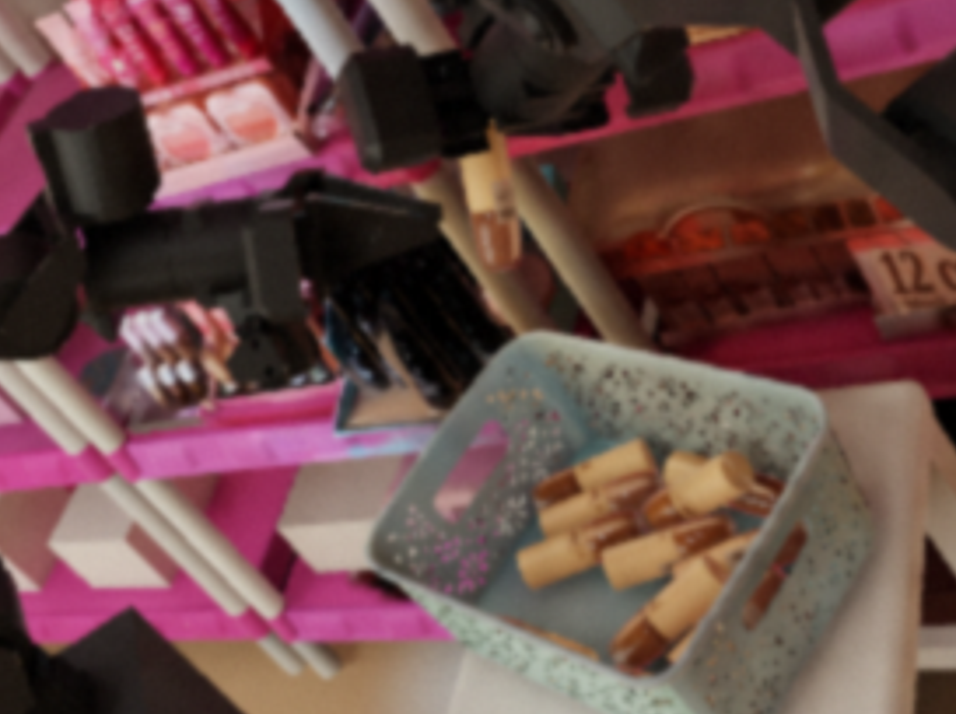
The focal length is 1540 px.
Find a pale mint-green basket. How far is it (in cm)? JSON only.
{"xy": [821, 463], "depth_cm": 88.6}
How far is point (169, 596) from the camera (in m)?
1.882
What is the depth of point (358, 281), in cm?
137.8
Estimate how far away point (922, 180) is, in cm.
41.2
